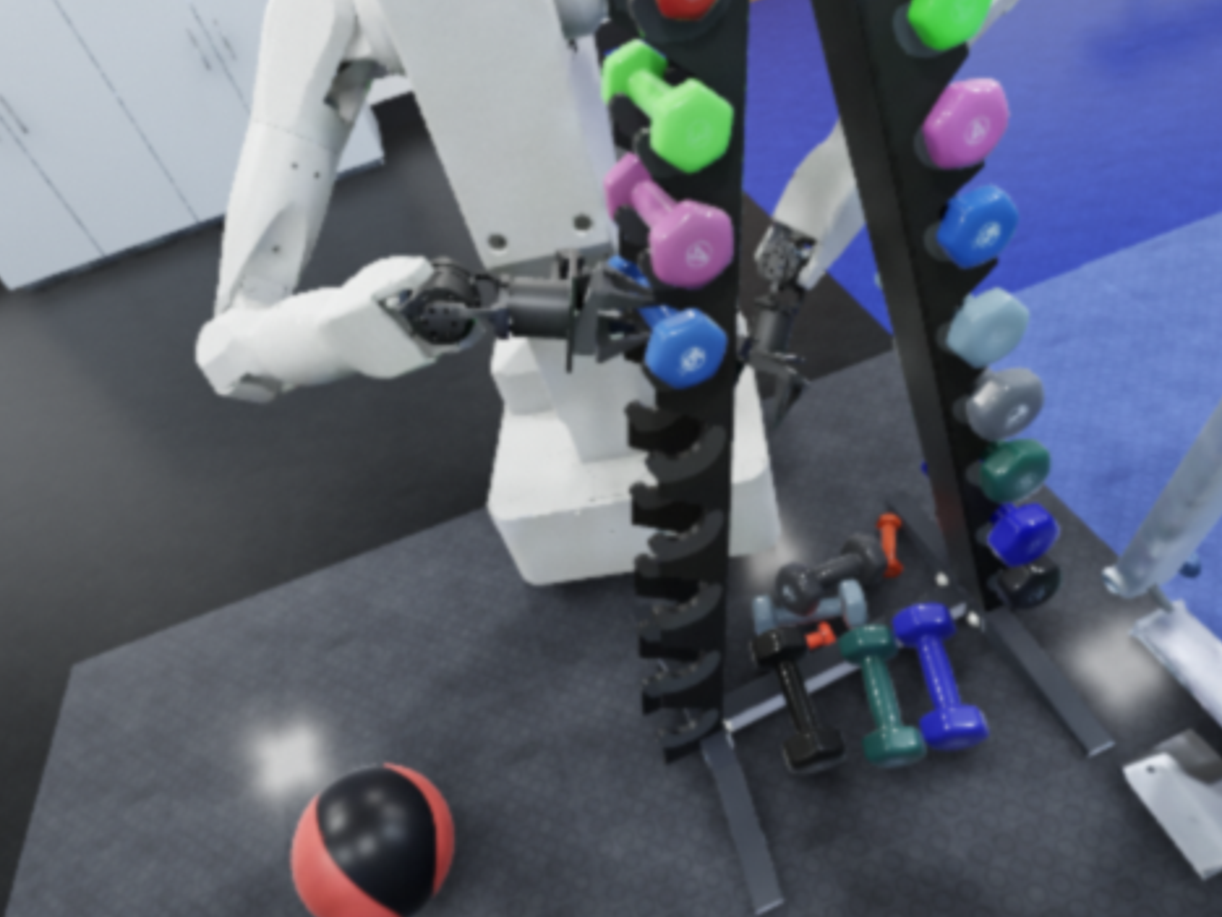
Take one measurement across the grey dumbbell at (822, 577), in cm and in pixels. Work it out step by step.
Actual span ~ 20.2 cm
Opposite edges: (778, 599), (882, 549)
Span in the image = sqrt((882 - 778)**2 + (599 - 549)**2) = 115 px
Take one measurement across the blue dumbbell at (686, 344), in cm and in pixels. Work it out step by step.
Actual span ~ 7.2 cm
Opposite edges: (647, 350), (725, 339)
Span in the image = sqrt((725 - 647)**2 + (350 - 339)**2) = 79 px
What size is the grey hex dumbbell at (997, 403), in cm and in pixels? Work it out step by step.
Actual span ~ 8.7 cm
Opposite edges: (966, 403), (1043, 403)
Span in the image = 1043 - 966 = 77 px
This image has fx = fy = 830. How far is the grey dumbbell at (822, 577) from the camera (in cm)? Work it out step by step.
Depth = focal length * actual span / span in the image = 830 * 20.2 / 115 = 145.8 cm
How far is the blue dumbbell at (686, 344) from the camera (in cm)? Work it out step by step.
Depth = focal length * actual span / span in the image = 830 * 7.2 / 79 = 75.6 cm
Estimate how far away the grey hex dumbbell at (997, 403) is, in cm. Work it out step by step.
Depth = focal length * actual span / span in the image = 830 * 8.7 / 77 = 93.8 cm
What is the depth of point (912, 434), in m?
1.695
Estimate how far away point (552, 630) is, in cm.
155.5
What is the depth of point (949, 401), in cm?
97.6
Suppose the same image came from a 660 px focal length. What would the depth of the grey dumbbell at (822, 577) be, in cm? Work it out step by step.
Depth = focal length * actual span / span in the image = 660 * 20.2 / 115 = 115.9 cm
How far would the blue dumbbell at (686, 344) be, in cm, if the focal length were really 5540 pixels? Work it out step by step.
Depth = focal length * actual span / span in the image = 5540 * 7.2 / 79 = 504.9 cm
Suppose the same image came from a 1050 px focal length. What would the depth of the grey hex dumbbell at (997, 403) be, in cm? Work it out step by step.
Depth = focal length * actual span / span in the image = 1050 * 8.7 / 77 = 118.6 cm
